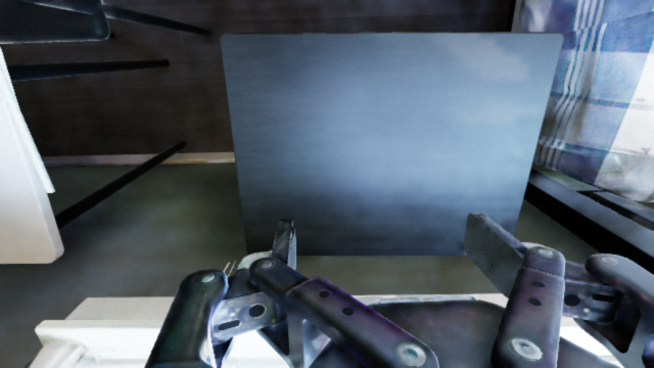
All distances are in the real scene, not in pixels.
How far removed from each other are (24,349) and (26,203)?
0.250 metres

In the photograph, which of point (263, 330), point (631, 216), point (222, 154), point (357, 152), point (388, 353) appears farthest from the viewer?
point (222, 154)

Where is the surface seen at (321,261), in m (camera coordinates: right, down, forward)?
(-0.010, 0.141, 0.573)

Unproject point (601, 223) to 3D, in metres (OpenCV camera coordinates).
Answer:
(0.465, 0.067, 0.532)

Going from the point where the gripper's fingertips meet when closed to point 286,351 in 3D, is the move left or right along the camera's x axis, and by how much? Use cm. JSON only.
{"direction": "left", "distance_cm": 4.0}

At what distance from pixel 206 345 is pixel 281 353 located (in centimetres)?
2.9

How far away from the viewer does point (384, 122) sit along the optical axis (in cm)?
48.0

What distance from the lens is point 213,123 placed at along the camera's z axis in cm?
114.6

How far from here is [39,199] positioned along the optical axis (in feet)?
1.768

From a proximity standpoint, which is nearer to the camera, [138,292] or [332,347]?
[332,347]

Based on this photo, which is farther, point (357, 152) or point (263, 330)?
point (357, 152)

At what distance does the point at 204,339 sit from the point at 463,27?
118.1cm

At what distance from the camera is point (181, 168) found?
3.521 feet

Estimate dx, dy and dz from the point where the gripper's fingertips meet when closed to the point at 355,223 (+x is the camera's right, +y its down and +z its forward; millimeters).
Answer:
(22, 49, 379)

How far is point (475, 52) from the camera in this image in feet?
1.453

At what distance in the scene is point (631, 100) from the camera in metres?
0.470

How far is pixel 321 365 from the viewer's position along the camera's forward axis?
0.073 m

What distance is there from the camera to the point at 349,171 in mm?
511

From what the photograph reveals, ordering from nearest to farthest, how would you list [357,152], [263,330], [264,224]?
[263,330] < [357,152] < [264,224]

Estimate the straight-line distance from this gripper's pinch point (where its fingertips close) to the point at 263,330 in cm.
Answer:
8.3

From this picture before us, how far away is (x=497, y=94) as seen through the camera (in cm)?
46.5

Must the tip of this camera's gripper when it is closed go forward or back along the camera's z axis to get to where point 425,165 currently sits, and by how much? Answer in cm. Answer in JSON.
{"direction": "forward", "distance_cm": 33.8}

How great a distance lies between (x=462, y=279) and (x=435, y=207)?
0.411 ft

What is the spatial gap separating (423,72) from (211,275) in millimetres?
437

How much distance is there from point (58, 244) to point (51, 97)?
83.2 cm

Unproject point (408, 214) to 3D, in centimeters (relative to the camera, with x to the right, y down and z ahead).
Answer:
(14.0, 5.2, 54.2)

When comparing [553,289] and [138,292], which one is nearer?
[553,289]
